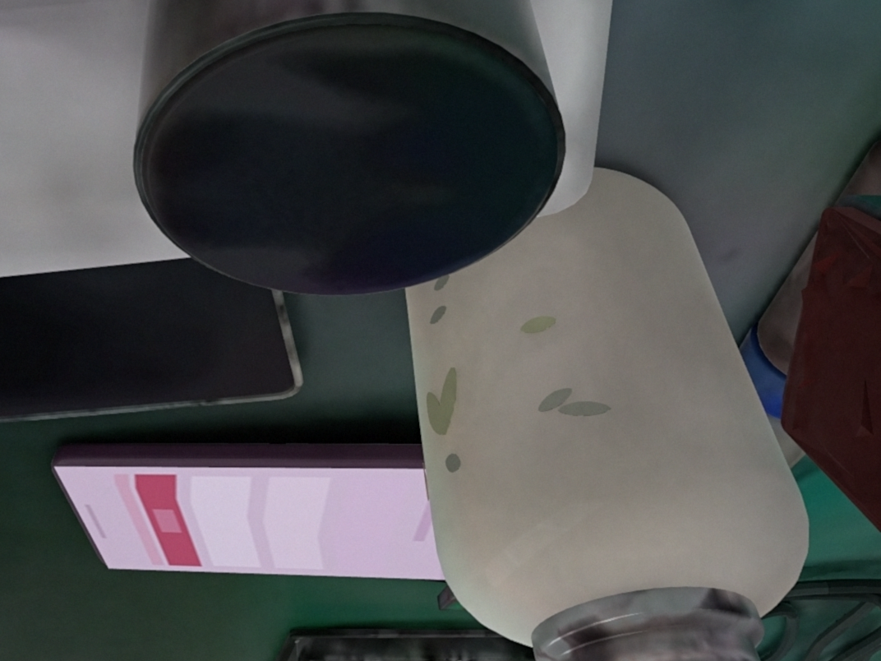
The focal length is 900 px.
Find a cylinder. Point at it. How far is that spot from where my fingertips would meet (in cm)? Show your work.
Where the fingertips would meet: pixel (314, 324), depth ~ 7.8 cm
Cylinder: pixel (333, 54), depth ~ 10.1 cm
Forward = object depth - fingertip depth = 10.1 - 7.8 = 2.3 cm
Right of the fingertips ~ 0.1 cm
Down from the fingertips ~ -2.9 cm
Distance = sqrt(forward**2 + right**2 + down**2) = sqrt(2.3**2 + 0.1**2 + (-2.9)**2) = 3.7 cm
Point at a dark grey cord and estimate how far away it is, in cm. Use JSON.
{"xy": [831, 632], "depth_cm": 46.8}
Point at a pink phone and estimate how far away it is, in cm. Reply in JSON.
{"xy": [366, 529], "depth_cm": 30.5}
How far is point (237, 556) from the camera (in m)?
0.324
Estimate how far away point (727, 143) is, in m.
0.213
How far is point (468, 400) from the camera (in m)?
0.183
